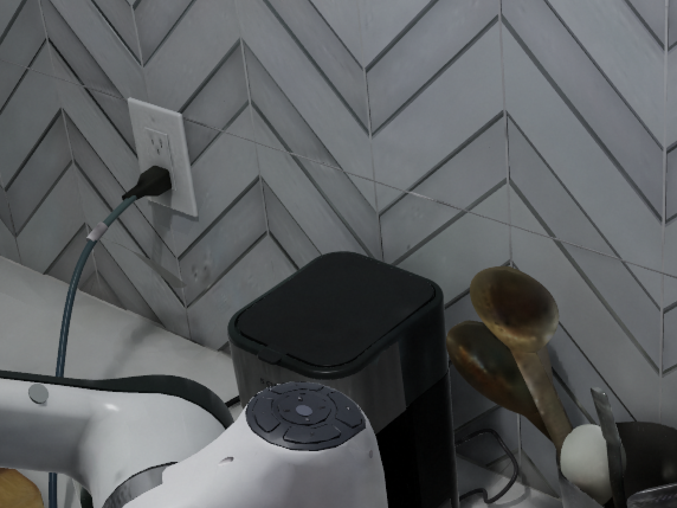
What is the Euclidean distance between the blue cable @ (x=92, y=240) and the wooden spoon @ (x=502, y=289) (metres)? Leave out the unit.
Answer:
0.5
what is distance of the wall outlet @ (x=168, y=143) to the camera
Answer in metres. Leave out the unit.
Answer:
1.6
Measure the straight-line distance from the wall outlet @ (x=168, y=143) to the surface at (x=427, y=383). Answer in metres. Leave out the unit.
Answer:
0.4
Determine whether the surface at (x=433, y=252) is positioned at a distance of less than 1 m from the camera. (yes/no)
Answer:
No
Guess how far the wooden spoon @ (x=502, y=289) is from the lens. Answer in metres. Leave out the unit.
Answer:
1.2
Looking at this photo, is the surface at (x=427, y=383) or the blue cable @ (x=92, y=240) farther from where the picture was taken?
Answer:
blue cable @ (x=92, y=240)
